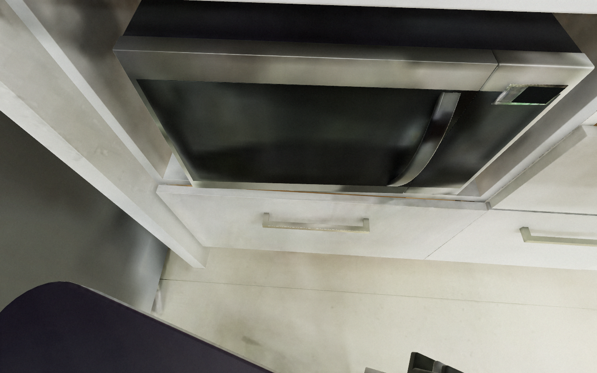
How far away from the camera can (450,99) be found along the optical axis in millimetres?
336

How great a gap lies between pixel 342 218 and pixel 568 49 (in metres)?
0.44

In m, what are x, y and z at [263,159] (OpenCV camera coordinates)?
(-0.057, -0.043, 0.456)

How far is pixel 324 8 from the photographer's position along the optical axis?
344 millimetres

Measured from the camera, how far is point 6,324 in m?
0.11

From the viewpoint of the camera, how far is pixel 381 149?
43.0cm

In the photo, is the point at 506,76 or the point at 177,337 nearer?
the point at 177,337

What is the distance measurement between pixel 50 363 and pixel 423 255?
86.1 centimetres

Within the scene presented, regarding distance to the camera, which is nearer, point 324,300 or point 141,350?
point 141,350

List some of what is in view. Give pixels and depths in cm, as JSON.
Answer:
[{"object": "microwave door", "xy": [326, 95], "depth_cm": 34.0}]

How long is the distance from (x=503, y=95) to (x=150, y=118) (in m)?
0.56

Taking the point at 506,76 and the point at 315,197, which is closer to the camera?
the point at 506,76

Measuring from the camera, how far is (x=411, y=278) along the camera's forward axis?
0.92 m

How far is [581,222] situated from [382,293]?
521mm

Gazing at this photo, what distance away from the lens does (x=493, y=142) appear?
41.2cm

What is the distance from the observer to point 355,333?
84.1 cm

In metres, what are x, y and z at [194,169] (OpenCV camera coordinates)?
(-0.178, -0.029, 0.484)

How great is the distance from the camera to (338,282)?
0.91 meters
